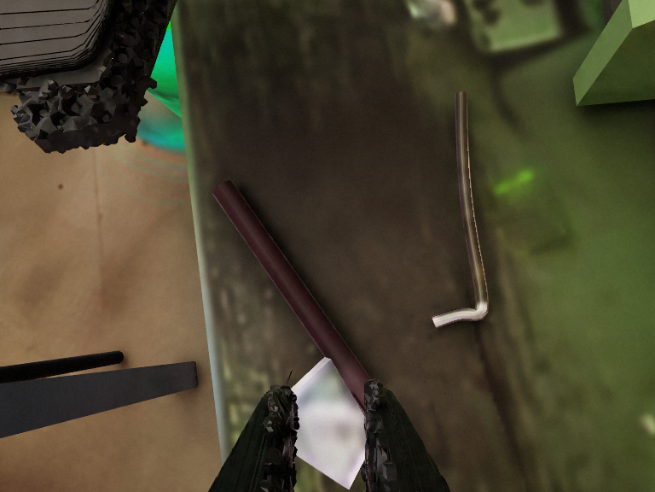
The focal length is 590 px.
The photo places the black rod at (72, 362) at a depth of 80.1 cm.
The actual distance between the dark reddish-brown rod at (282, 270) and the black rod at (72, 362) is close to 71.7 cm.
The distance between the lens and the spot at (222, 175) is 20.1 cm.
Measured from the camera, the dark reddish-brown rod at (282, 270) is 18.5 cm away.
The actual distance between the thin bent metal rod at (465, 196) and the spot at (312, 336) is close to 6.5 cm.
